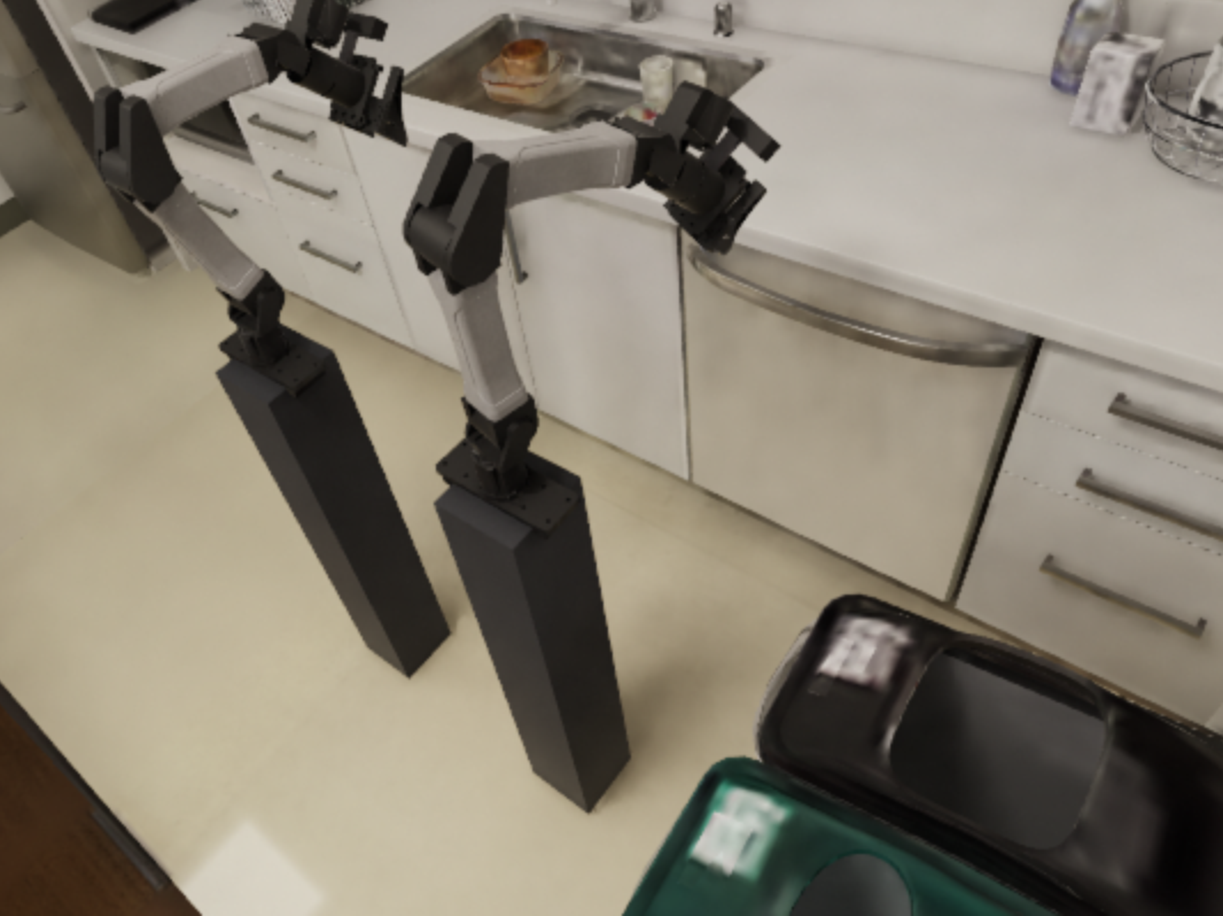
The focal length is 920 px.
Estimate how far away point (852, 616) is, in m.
1.243
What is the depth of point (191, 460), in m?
2.642
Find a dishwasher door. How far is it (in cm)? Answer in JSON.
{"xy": [845, 414], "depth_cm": 165.7}
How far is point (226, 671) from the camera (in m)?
2.139
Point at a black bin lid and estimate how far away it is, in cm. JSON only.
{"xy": [852, 673], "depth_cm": 117.1}
